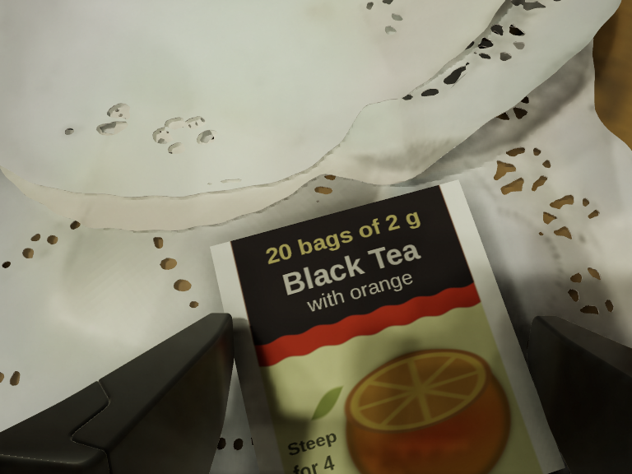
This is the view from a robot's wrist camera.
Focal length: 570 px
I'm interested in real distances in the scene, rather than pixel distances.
[INFO] point (418, 407) → point (613, 127) length: 8.5 cm.
[INFO] range to the doily at (411, 135): 12.9 cm.
[INFO] closer one (point (299, 382), point (166, 364)): Point (166, 364).
[INFO] point (50, 426) observed depth: 6.5 cm.
[INFO] lens-to-point (418, 407) distance: 10.8 cm.
[INFO] depth of point (21, 113): 13.8 cm.
[INFO] direct distance point (21, 113)–the doily at (411, 135): 9.4 cm.
